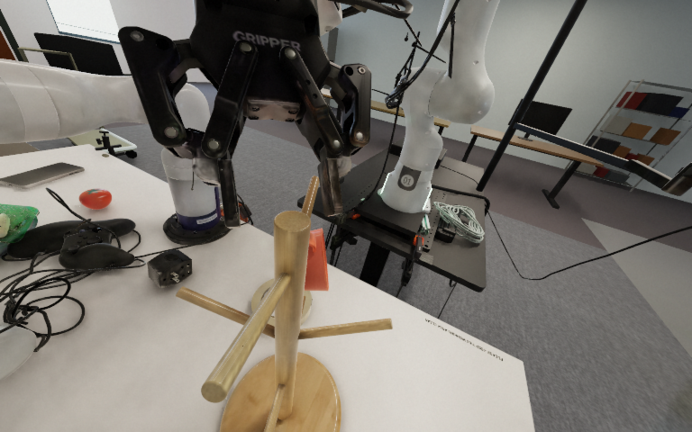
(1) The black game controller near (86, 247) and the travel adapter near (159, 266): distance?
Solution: 15.2cm.
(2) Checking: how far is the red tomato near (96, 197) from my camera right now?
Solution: 59.2cm.
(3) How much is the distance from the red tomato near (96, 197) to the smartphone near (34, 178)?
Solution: 27.5cm.
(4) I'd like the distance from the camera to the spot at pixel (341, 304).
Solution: 50.0cm.
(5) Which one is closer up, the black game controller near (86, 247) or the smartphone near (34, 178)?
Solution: The black game controller.
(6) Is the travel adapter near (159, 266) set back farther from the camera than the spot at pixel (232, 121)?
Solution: Yes.
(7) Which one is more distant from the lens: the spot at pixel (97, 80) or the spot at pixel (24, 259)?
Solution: The spot at pixel (24, 259).
